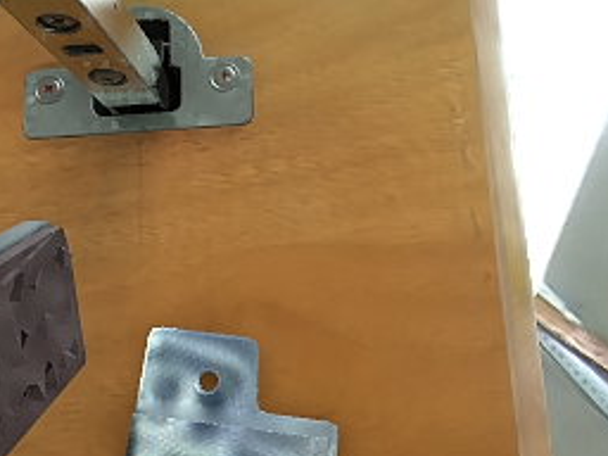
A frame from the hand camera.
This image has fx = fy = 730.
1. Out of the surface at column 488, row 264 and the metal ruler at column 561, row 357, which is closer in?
surface at column 488, row 264
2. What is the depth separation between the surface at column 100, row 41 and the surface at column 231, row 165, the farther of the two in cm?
3
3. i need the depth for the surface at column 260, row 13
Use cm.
21
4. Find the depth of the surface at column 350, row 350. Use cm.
18
